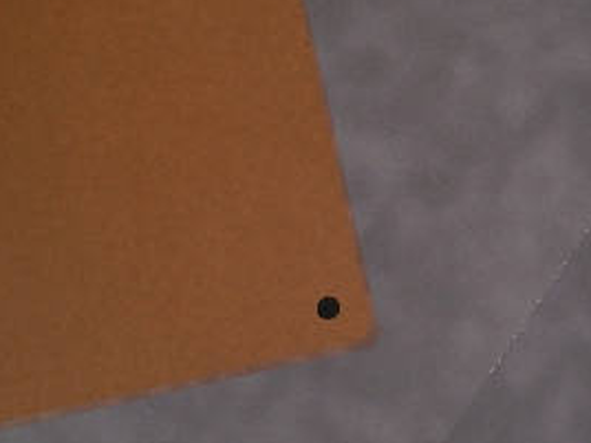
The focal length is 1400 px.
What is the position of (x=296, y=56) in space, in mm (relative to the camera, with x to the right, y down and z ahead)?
(1, -88, 752)

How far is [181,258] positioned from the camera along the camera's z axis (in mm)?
746

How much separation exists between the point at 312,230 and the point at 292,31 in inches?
4.21

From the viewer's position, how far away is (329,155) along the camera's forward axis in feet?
2.445

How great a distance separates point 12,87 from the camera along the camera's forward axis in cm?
76.3

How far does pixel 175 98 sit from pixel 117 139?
3.8cm

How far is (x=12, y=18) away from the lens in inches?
30.19

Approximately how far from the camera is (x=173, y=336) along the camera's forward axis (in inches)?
29.20

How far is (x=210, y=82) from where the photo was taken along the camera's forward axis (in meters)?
0.754

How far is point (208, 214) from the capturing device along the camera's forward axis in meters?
0.747

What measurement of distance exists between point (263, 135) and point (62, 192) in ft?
0.362

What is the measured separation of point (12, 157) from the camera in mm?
759

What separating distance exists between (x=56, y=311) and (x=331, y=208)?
6.09 inches

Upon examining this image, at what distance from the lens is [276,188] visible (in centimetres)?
74.6

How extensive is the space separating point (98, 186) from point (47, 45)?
8.1cm

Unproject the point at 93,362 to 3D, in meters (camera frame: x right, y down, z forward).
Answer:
(-0.105, 0.074, 0.744)

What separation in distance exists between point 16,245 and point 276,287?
0.457 feet

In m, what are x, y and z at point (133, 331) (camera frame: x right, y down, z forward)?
(-0.085, 0.058, 0.744)
